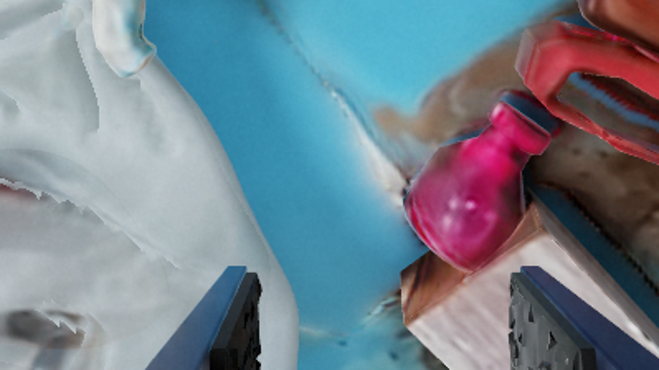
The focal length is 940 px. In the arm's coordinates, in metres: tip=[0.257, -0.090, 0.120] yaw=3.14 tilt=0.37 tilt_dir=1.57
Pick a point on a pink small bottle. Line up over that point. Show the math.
Pink small bottle: pixel (459, 184)
Spot straight below the gripper: (366, 113)
Gap right in the picture ≈ 0.025 m
Gap up in the picture ≈ -0.013 m
Picture right, in the arm's axes = (cos(yaw), sin(yaw)) = (cos(3.14), sin(3.14)) = (-1.000, 0.002)
Picture up, in the arm's axes = (-sin(yaw), cos(yaw)) = (-0.002, -1.000)
Move = gap right · picture right + gap up · picture up = 0.025 · (-1.000, 0.002) + (-0.013) · (-0.002, -1.000) = (-0.025, 0.013) m
New position = tip + move = (0.257, -0.090) + (-0.025, 0.013) = (0.232, -0.077) m
Distance to move = √((-0.025)² + 0.013²) = 0.028 m
Lined up before moving (within 0.02 m)? 0.028 ≥ 0.02, so no
